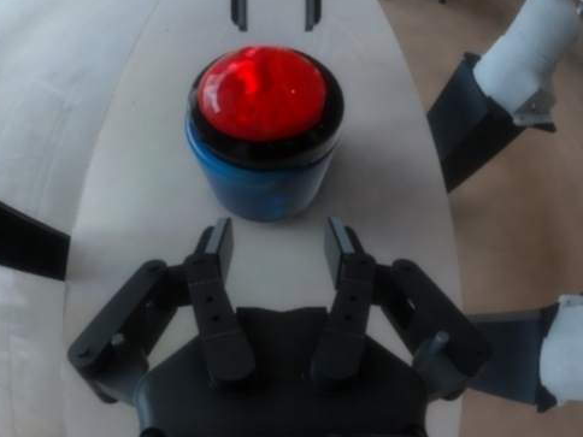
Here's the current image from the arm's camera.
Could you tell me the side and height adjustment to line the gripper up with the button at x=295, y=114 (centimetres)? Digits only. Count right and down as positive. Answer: +0.9, -6.2
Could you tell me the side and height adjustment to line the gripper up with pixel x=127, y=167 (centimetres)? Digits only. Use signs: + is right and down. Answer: -15.4, -0.4
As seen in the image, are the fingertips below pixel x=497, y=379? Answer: no
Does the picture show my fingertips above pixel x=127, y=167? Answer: no
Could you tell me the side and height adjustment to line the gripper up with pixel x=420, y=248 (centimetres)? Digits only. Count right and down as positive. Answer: +13.2, +5.5
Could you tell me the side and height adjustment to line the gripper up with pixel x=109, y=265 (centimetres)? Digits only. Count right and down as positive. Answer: -15.6, +6.7
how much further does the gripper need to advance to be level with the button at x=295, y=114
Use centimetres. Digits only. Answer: 2.2
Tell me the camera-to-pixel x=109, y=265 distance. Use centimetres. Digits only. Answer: 23.2
